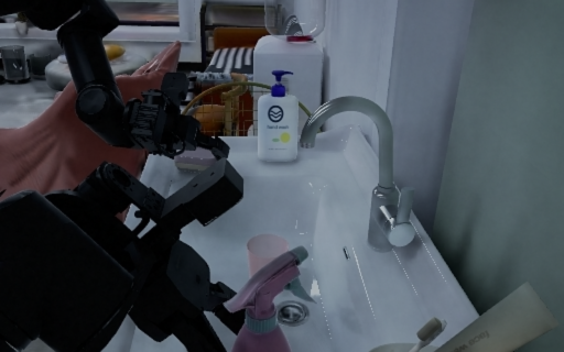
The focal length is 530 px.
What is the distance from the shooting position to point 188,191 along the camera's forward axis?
476mm

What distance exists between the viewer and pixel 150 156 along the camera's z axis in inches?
47.47

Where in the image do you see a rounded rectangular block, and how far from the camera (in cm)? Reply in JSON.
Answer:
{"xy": [186, 166], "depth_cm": 117.6}

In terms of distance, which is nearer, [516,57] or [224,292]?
[224,292]

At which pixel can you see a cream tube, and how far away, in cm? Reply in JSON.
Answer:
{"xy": [525, 311], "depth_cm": 50.7}

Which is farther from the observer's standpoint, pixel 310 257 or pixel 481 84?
pixel 310 257

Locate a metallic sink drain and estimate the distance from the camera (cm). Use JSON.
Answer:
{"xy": [293, 309], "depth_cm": 96.0}

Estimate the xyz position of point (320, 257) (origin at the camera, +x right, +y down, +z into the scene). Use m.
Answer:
(0.076, 0.165, 1.063)

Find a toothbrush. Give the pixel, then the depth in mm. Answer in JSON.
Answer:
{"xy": [431, 331], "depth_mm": 503}

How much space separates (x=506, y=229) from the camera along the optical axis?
0.820 meters

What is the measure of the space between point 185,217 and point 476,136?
648mm

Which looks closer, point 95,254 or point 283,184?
point 95,254

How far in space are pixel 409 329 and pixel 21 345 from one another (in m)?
0.512

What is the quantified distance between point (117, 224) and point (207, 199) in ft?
0.255

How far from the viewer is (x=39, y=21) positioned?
1017mm

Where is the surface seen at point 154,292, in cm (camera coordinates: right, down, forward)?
(-11.3, 10.3, 46.9)

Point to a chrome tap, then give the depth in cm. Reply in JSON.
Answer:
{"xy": [376, 238], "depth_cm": 89.2}

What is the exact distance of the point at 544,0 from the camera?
0.723m

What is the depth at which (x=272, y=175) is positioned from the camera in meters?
1.181

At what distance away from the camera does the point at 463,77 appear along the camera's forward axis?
101.2cm

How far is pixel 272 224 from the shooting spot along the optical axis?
116.8 cm

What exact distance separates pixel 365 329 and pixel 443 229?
420 millimetres

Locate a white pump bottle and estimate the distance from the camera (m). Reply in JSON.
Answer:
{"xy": [284, 118], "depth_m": 1.200}
